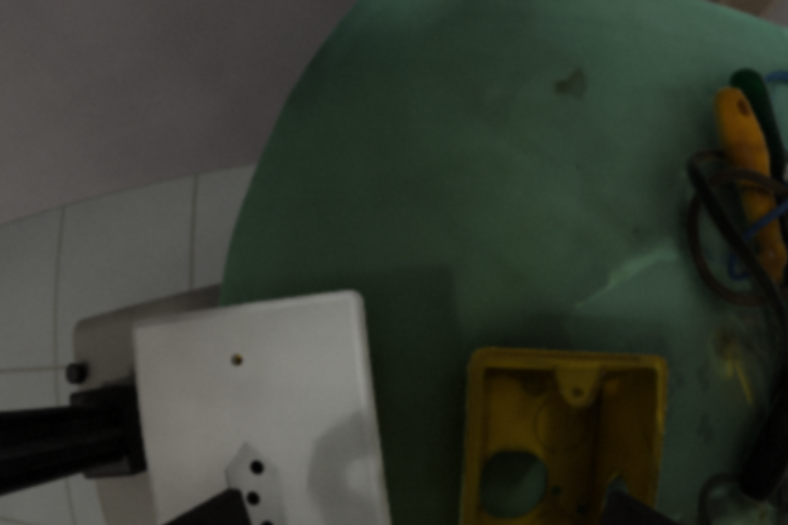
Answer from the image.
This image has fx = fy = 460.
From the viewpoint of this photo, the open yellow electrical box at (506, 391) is 0.18 m away.
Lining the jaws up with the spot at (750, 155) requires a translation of 0.15 m right and 0.09 m up.
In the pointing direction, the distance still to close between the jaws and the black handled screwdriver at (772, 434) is 0.05 m.
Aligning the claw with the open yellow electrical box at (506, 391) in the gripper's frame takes 0.03 m right and 0.01 m down.
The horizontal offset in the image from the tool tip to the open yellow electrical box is 0.03 m right.
